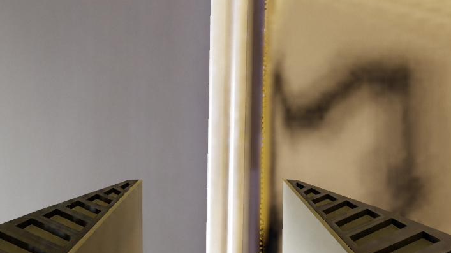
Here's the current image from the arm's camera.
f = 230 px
**Question:** Find the left/right offset of the spot at (237, 73) relative to the tips of the gripper. Round it. Answer in a sentence.
**Answer:** The left/right displacement of the spot at (237, 73) relative to the tool tip is 0.01 m to the right.

**Question:** What two moves in the plane perpendicular to the gripper's axis would put the TCP in line with the spot at (423, 150)? Round it. Answer in a sentence.
**Answer:** Aligning the claw with the spot at (423, 150) in the tool frame takes 0.12 m to the right and 0.01 m up.

**Question:** The spot at (423, 150): still ahead of the fingertips after they advance 0.1 m in the direction they face? True or false?
**Answer:** false

